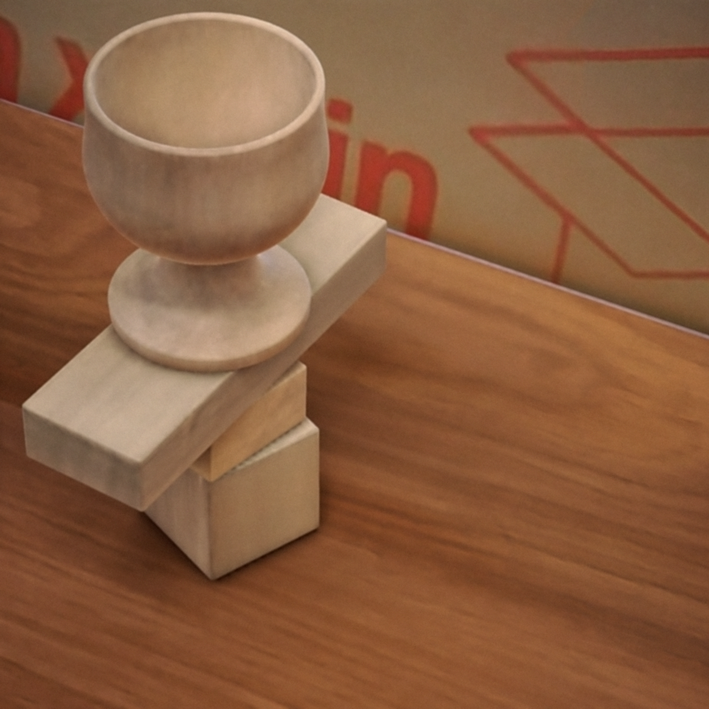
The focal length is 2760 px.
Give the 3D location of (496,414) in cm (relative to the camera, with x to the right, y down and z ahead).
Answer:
(3.2, 1.4, 63.2)

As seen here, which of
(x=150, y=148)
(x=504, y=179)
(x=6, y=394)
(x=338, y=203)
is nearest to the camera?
(x=150, y=148)

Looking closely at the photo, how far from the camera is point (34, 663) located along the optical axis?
0.573 m

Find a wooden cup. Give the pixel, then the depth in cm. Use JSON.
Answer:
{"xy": [208, 209], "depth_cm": 51.9}

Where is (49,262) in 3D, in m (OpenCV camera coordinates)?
(-0.074, -0.022, 0.670)

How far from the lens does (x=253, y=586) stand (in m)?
0.590

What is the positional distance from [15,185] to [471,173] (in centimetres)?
11.4

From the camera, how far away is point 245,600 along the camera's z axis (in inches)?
23.13

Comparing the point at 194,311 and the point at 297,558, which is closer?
the point at 194,311

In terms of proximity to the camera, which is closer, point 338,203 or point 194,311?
point 194,311

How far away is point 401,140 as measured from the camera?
69.1 centimetres

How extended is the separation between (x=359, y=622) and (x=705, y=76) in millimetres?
159

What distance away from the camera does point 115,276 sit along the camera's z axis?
1.858 feet

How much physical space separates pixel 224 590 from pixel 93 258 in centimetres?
11.6

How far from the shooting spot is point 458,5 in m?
0.668

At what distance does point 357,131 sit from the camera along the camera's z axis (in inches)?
27.40

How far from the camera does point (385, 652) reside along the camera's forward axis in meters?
0.577

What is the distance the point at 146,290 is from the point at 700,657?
0.455 feet
